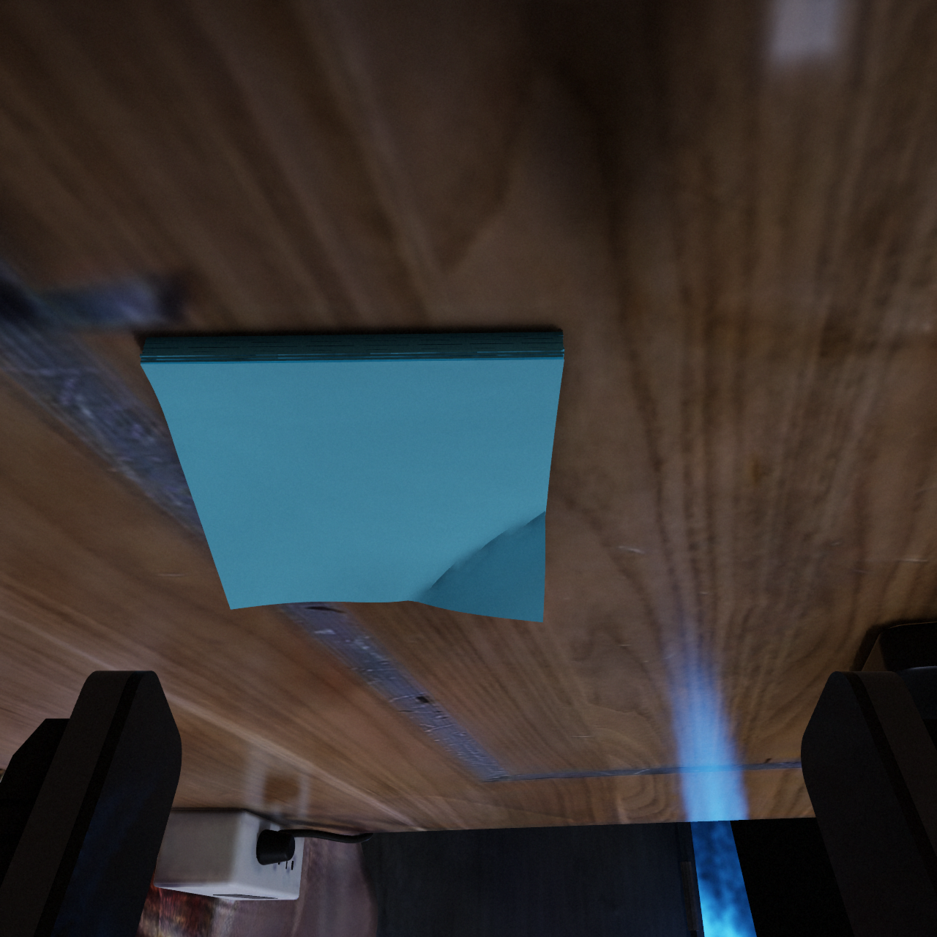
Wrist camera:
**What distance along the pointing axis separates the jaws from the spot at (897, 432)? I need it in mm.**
That'd be 77 mm.

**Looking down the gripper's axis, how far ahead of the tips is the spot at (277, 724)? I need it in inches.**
It's 6.4 in.

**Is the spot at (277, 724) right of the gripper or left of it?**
The answer is left.

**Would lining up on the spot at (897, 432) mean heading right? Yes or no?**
yes

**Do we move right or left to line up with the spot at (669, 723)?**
I'm going with right.

